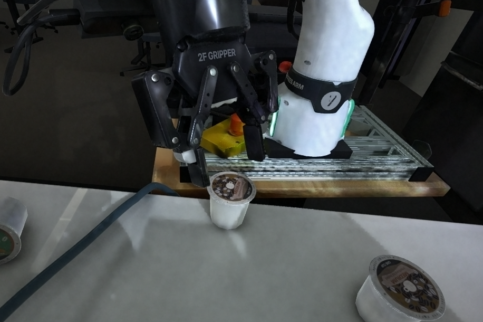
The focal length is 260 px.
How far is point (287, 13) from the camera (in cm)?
44.6
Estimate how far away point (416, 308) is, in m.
0.181
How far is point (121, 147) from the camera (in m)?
1.883
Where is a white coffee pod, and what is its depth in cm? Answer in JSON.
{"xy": [226, 202], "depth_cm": 24.9}
